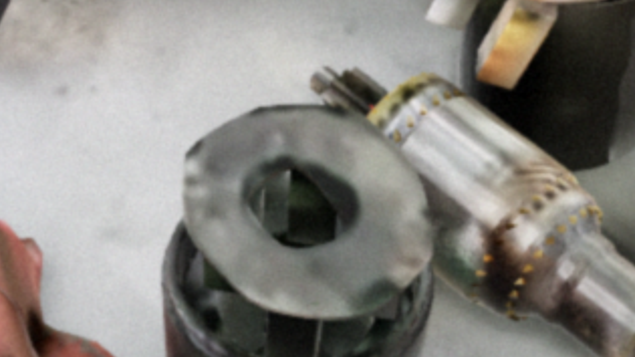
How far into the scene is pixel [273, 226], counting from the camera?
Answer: around 49cm
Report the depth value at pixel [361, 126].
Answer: around 44cm
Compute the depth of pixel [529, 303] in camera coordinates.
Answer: around 53cm
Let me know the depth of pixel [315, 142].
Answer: around 44cm
